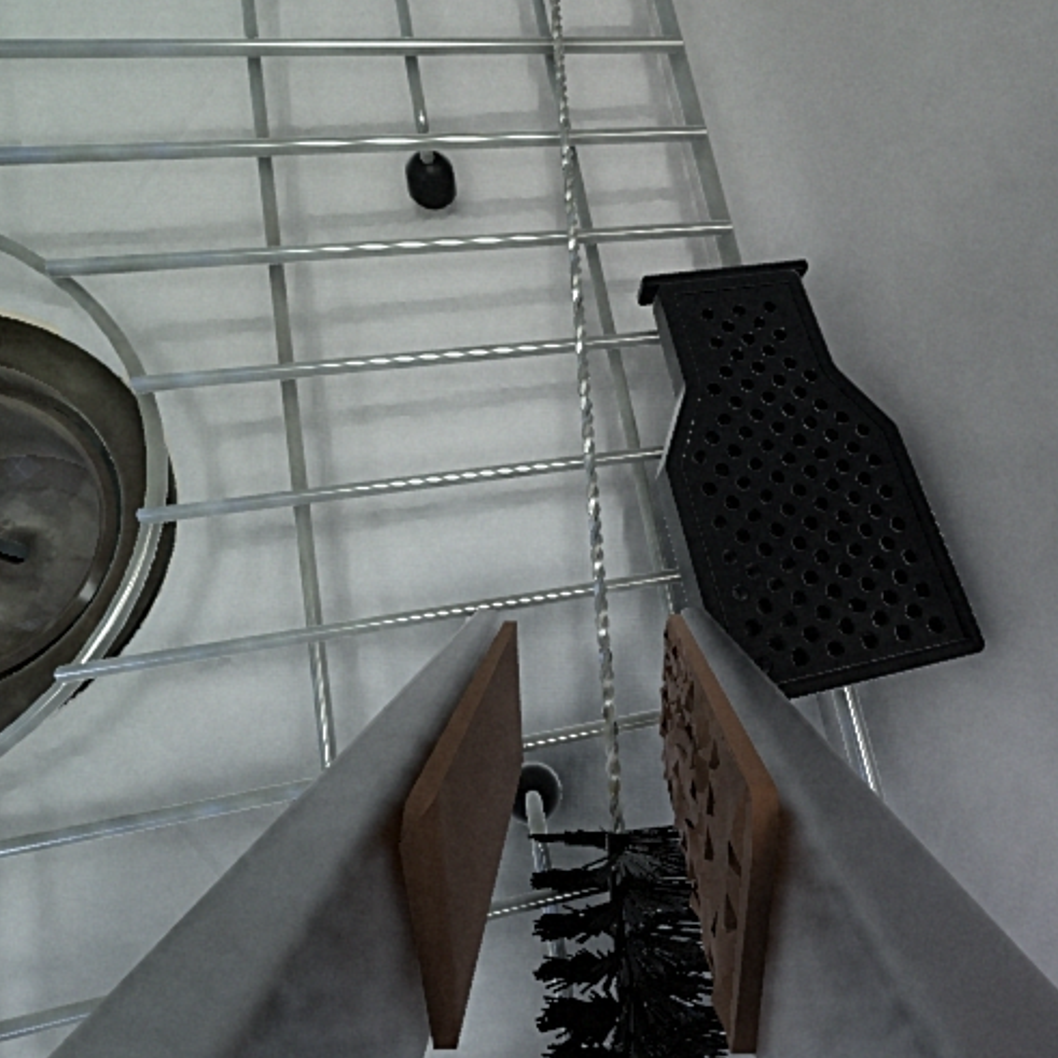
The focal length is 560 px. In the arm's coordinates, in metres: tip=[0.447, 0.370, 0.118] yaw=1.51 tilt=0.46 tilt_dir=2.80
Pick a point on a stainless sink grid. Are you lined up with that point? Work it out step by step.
Stainless sink grid: pixel (436, 195)
Spot straight below the gripper: (567, 695)
Gap right in the picture ≈ -0.035 m
Gap up in the picture ≈ 0.126 m
Picture right, in the arm's axes = (cos(yaw), sin(yaw)) = (cos(1.51), sin(1.51)) = (0.061, 0.998)
Picture up, in the arm's axes = (-sin(yaw), cos(yaw)) = (-0.998, 0.061)
Move = gap right × picture right + gap up × picture up = -0.035 × (0.061, 0.998) + 0.126 × (-0.998, 0.061) = (-0.128, -0.027) m
Target = tip + move = (0.447, 0.370) + (-0.128, -0.027) = (0.319, 0.343) m
Distance to move = √((-0.128)² + (-0.027)²) = 0.131 m
Lined up (within 0.02 m)? 0.131 ≥ 0.02, so no
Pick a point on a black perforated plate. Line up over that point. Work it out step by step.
Black perforated plate: pixel (796, 513)
Spot straight below the gripper: (567, 695)
Gap right in the picture ≈ 0.042 m
Gap up in the picture ≈ 0.035 m
Picture right, in the arm's axes = (cos(yaw), sin(yaw)) = (cos(1.51), sin(1.51)) = (0.061, 0.998)
Picture up, in the arm's axes = (-sin(yaw), cos(yaw)) = (-0.998, 0.061)
Move = gap right × picture right + gap up × picture up = 0.042 × (0.061, 0.998) + 0.035 × (-0.998, 0.061) = (-0.032, 0.044) m
Target = tip + move = (0.447, 0.370) + (-0.032, 0.044) = (0.415, 0.414) m
Distance to move = √((-0.032)² + 0.044²) = 0.054 m
Already lined up (within 0.02 m)? 0.054 ≥ 0.02, so no
